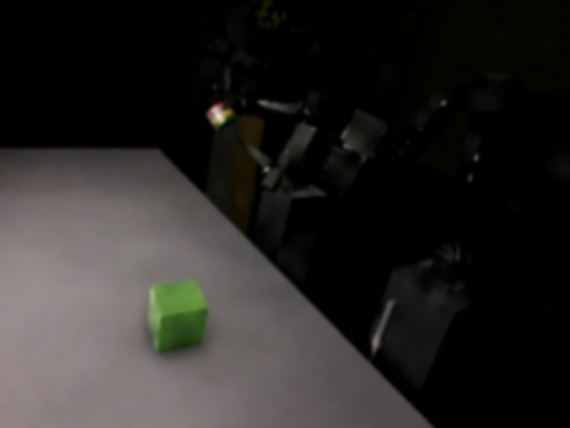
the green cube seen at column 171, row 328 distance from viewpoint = 46.7 centimetres
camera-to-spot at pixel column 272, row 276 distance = 68.3 centimetres
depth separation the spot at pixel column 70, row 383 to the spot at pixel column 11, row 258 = 15.1 centimetres
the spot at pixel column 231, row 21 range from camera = 64.8 centimetres
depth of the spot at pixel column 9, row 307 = 48.1 centimetres
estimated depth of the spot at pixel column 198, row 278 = 62.8 centimetres
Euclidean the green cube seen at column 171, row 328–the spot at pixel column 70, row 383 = 11.8 centimetres
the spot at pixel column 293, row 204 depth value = 107.1 centimetres
